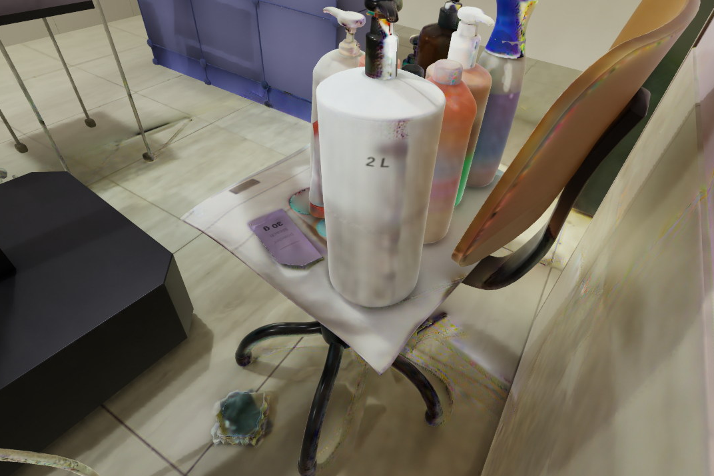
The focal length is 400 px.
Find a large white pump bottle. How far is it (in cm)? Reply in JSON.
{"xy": [372, 155], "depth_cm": 34.3}
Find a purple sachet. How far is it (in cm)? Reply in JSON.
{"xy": [281, 229], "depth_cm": 53.5}
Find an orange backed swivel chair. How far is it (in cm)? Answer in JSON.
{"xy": [541, 173], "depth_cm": 28.6}
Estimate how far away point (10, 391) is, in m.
0.685
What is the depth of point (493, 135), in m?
0.580
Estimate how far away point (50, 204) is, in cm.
100.8
